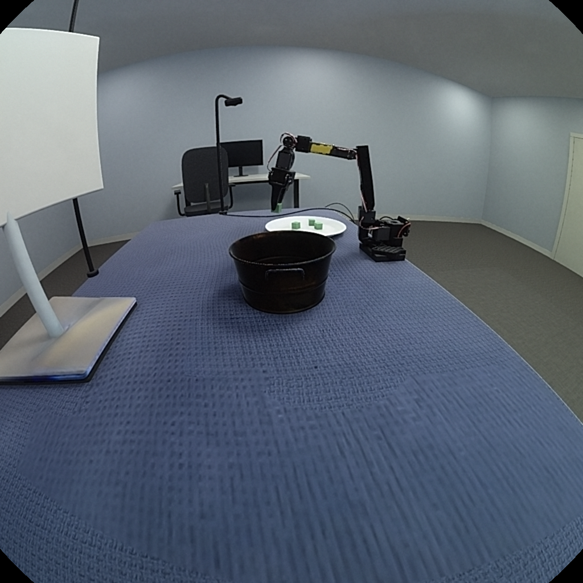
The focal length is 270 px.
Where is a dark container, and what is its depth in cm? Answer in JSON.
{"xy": [274, 269], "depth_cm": 35.9}
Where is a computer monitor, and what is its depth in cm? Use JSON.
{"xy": [65, 120], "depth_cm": 26.3}
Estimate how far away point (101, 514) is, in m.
0.13
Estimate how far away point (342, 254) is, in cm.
62.8
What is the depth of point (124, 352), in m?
0.32
